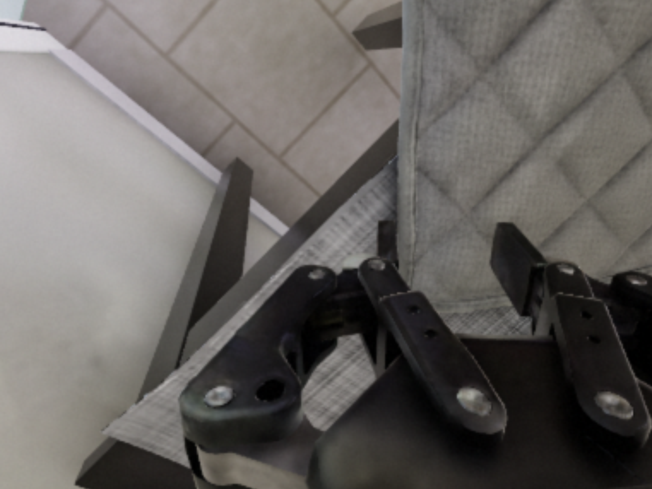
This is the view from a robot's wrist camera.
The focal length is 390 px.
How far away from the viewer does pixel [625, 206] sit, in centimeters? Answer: I'd estimate 21.9 centimeters.
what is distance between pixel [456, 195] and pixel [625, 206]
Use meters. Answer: My estimate is 0.113 meters.
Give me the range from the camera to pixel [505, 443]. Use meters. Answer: Roughly 0.069 meters.
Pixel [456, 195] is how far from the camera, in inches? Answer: Looks like 8.0 inches.
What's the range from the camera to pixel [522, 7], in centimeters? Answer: Looks like 16.6 centimeters.
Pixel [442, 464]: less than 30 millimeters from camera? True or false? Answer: False
